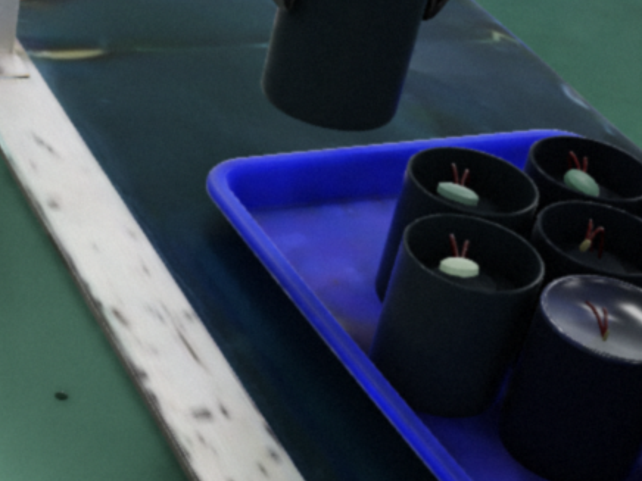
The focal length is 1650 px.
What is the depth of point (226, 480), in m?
0.67
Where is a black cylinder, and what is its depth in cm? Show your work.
Location: (371, 38)
Endpoints: (276, 11), (413, 49)
Size in the image = √((413 - 276)² + (49 - 11)²) = 142 px
True size ≈ 6.1 cm
Distance = focal length × true size / size in the image = 1650 × 6.1 / 142 = 70.9 cm
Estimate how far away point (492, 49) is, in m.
1.08
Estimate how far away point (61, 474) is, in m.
0.67
